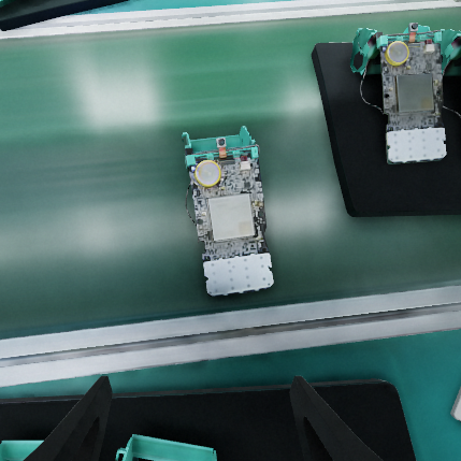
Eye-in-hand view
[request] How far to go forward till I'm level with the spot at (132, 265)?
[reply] 13.7 centimetres more.
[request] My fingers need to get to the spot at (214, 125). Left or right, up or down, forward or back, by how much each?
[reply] I'd say 1.9 centimetres to the right, 10.1 centimetres up and 26.8 centimetres forward.
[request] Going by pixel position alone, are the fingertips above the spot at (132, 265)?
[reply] No.
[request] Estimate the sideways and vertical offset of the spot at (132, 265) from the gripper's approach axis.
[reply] The sideways and vertical offset from the gripper's axis to the spot at (132, 265) is 6.7 centimetres to the left and 2.2 centimetres down.
